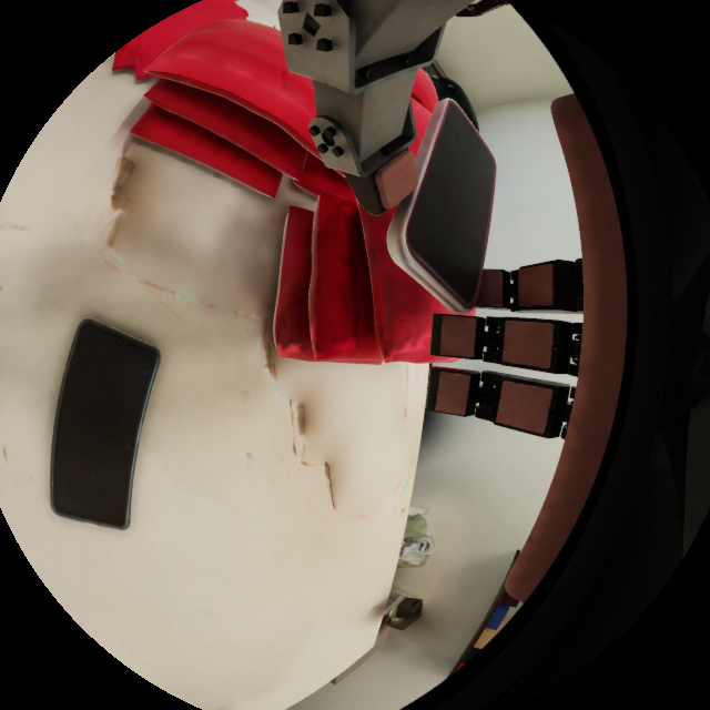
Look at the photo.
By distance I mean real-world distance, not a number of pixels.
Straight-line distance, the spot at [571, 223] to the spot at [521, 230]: 383 mm.
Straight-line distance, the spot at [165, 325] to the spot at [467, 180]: 259 mm.
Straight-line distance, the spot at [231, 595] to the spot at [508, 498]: 1715 mm.
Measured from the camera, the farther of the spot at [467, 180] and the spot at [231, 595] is the spot at [231, 595].
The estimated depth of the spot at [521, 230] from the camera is 1451 mm.
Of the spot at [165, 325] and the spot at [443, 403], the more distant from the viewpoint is the spot at [165, 325].
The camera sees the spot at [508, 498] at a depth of 1338 mm.
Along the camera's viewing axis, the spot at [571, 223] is 1208 mm out.
